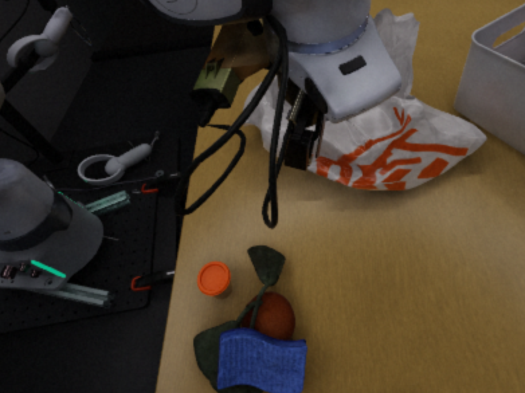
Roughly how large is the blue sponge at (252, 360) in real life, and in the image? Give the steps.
Actual size ~ 10.8 cm
Endpoints: (218, 356), (304, 366)
Size in the image = sqrt((304 - 218)**2 + (366 - 356)**2) = 87 px
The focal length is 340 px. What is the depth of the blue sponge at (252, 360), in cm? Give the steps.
Distance = focal length * actual size / size in the image = 340 * 10.8 / 87 = 42.2 cm
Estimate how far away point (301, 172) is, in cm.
67.1
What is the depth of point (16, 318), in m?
0.641
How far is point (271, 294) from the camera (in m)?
0.479
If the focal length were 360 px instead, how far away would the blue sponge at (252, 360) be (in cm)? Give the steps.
Distance = focal length * actual size / size in the image = 360 * 10.8 / 87 = 44.7 cm
